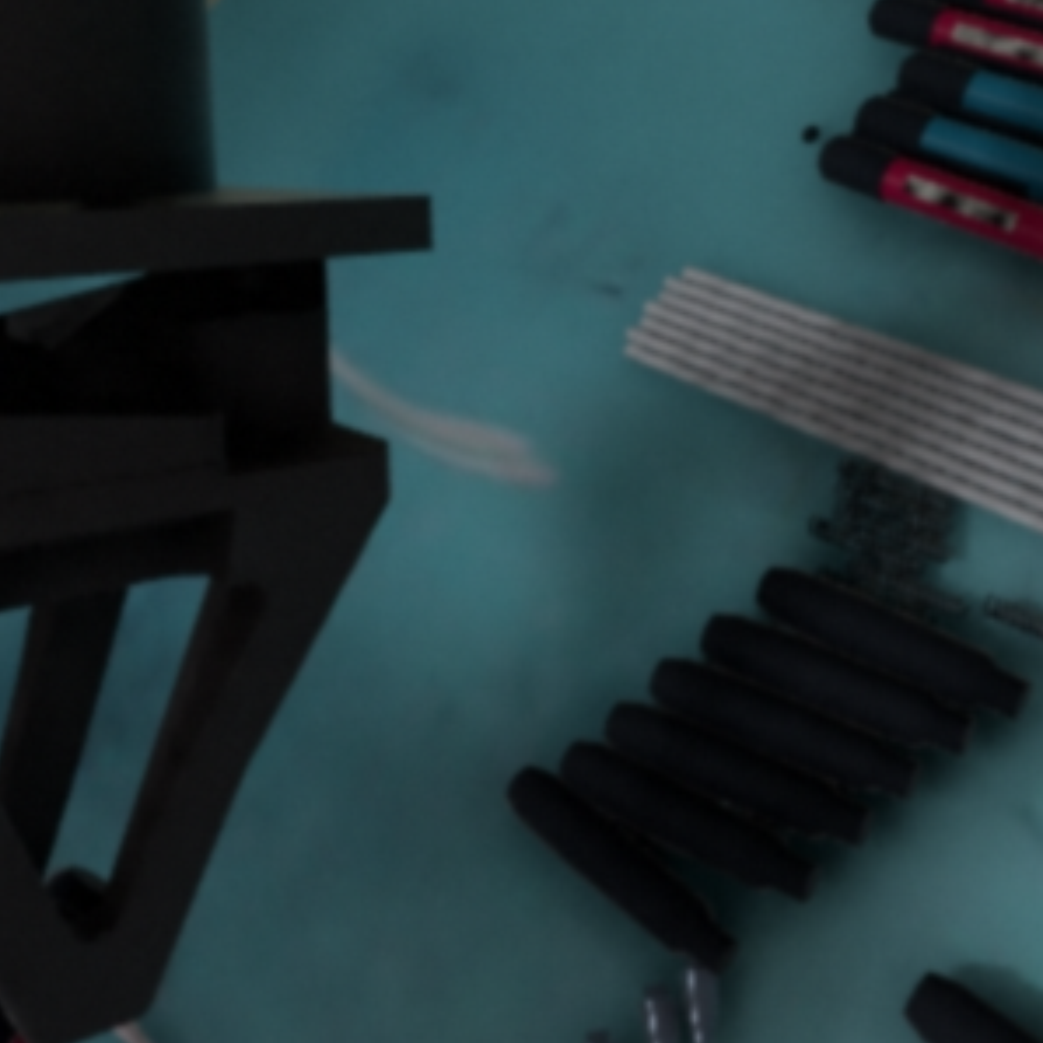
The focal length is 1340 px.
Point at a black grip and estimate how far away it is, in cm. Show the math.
Position in the image: (806, 817)
Opposite edges: (605, 718), (870, 830)
Apparent size = sqrt((870 - 605)**2 + (830 - 718)**2) = 288 px
True size ~ 5.1 cm
Depth = focal length * true size / apparent size = 1340 * 5.1 / 288 = 23.7 cm
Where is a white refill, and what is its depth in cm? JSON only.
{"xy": [988, 397], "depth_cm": 26.4}
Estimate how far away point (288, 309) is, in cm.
15.5
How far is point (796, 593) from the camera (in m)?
0.252
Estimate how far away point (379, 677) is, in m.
0.292
